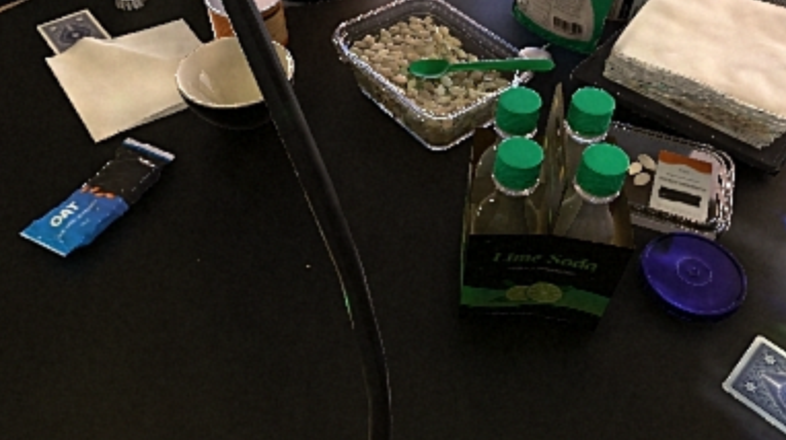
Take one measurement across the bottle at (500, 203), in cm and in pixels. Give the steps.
Physical size ≈ 3.7 cm
Endpoints: (479, 203), (532, 203)
Size in pixels = 532 − 479 = 53 px
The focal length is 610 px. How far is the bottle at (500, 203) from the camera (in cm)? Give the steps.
Distance from the camera = focal length × physical size ÷ size in pixels = 610 × 3.7 ÷ 53 = 42.6 cm
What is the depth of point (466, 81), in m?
0.64
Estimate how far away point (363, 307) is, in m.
0.12
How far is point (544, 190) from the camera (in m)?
0.45
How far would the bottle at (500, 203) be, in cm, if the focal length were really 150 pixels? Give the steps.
Distance from the camera = focal length × physical size ÷ size in pixels = 150 × 3.7 ÷ 53 = 10.5 cm
